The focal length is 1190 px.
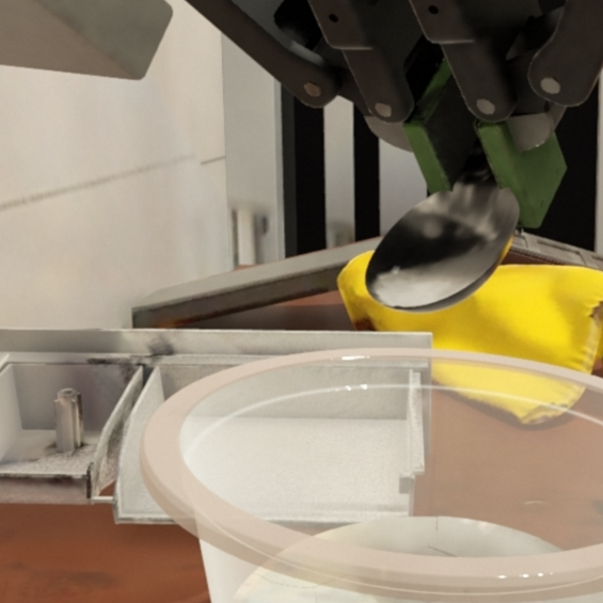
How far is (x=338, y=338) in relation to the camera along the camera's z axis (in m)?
0.497

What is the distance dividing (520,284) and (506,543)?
32.1 centimetres

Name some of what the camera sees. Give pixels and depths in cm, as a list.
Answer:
- dark metal spoon (460,254): 30.2 cm
- grey bent slab (202,302): 76.0 cm

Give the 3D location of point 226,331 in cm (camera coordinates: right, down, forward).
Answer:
(-3.1, 1.3, 50.1)

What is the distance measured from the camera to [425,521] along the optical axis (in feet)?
1.159

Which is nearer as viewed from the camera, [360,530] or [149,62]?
[149,62]

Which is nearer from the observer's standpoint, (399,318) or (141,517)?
(141,517)

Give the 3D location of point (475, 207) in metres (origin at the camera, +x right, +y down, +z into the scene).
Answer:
(0.045, -0.024, 0.306)

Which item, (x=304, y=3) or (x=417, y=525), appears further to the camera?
(x=417, y=525)

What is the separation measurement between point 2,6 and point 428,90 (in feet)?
0.518

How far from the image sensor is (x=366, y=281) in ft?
0.974

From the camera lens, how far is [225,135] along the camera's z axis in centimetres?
110.8

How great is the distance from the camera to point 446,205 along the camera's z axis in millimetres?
310

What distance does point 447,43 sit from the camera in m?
0.265

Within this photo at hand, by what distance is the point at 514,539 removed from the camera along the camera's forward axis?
1.118 ft

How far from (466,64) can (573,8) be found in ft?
0.107

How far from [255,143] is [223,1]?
32.23 inches

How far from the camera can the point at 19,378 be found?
50.3cm
